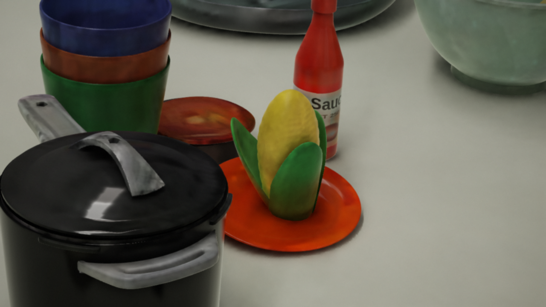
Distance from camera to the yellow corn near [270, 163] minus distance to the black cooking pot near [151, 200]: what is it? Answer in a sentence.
It's 140 mm deeper.

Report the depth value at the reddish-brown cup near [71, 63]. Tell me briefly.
Roughly 745 mm from the viewpoint.

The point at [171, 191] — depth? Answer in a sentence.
It's roughly 622 mm from the lens.

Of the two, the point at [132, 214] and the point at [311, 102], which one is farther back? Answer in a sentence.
I'd go with the point at [311, 102].

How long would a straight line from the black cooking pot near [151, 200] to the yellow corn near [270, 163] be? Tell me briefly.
Best guess: 152 mm.

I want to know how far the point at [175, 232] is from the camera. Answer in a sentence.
The point at [175, 232] sits about 601 mm away.

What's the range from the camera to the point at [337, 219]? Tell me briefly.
777 mm.

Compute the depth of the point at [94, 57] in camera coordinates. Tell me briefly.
Roughly 739 mm from the viewpoint.

